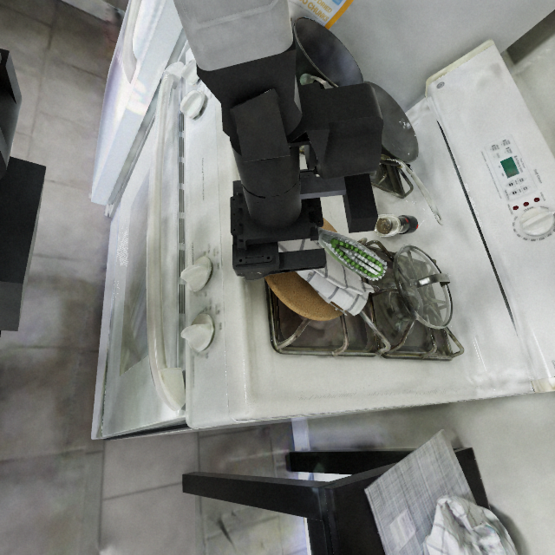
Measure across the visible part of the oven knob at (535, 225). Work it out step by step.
Real span ≈ 5.6 cm
Edges: (535, 236), (537, 207)
Span in pixels = √((537 - 535)² + (236 - 207)²) = 29 px
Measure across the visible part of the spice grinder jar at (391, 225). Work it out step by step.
Real span ≈ 4.5 cm
Edges: (391, 213), (391, 235)
Span in pixels = 235 - 213 = 22 px
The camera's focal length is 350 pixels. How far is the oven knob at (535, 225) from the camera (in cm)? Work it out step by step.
Distance = focal length × real span / span in pixels = 350 × 5.6 / 29 = 67.6 cm
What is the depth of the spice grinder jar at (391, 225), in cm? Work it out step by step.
Distance = focal length × real span / span in pixels = 350 × 4.5 / 22 = 71.6 cm
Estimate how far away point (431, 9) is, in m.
0.763
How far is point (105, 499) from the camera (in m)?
1.027
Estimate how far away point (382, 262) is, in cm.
44.9
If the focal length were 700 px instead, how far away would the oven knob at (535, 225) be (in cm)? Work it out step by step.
Distance = focal length × real span / span in pixels = 700 × 5.6 / 29 = 135.2 cm
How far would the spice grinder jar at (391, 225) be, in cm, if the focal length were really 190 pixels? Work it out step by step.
Distance = focal length × real span / span in pixels = 190 × 4.5 / 22 = 38.9 cm
